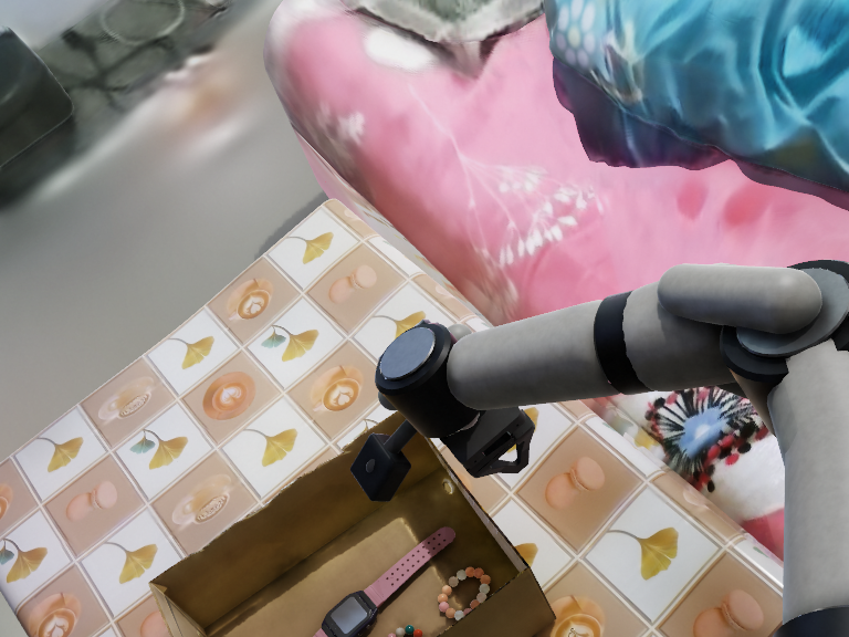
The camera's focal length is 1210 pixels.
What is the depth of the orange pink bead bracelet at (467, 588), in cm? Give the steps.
Real size ≈ 5.6 cm
Edge pixels: (440, 610), (485, 575)
Apparent size = √((485 - 440)² + (610 - 575)²) = 57 px
Distance = focal length · real size / apparent size = 1210 · 5.6 / 57 = 118.9 cm
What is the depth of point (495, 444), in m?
0.99
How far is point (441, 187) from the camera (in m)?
1.49
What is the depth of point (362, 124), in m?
1.61
